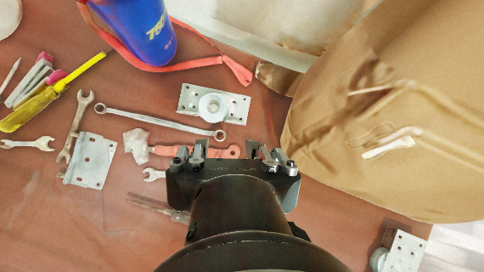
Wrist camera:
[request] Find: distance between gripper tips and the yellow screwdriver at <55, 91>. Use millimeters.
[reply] Looks like 280 millimetres.
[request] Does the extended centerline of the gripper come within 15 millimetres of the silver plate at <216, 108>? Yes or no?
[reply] No
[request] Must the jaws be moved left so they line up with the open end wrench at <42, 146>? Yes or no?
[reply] Yes
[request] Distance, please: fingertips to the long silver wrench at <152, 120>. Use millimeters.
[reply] The gap is 126 millimetres.
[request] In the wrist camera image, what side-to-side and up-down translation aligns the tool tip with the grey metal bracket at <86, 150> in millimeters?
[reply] About 223 millimetres left and 30 millimetres down.
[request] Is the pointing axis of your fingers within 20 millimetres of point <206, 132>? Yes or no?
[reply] No
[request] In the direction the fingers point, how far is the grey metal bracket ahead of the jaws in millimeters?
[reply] Around 41 millimetres to go.
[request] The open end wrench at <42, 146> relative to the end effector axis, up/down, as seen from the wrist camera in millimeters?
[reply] Roughly 23 millimetres down.
